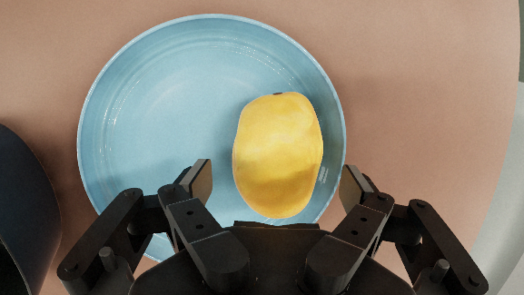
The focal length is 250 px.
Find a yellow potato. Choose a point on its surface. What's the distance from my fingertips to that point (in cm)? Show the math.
Where the fingertips would meet: at (276, 173), depth ≈ 15.3 cm
Yellow potato: at (289, 158), depth ≈ 15.1 cm
Forward = object depth - fingertip depth = 15.1 - 15.3 = -0.2 cm
Right of the fingertips ≈ 0.8 cm
Down from the fingertips ≈ -0.9 cm
Straight-line distance = sqrt(forward^2 + right^2 + down^2) = sqrt((-0.2)^2 + 0.8^2 + (-0.9)^2) = 1.2 cm
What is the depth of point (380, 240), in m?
0.106
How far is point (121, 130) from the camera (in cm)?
16.0
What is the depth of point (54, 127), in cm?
14.6
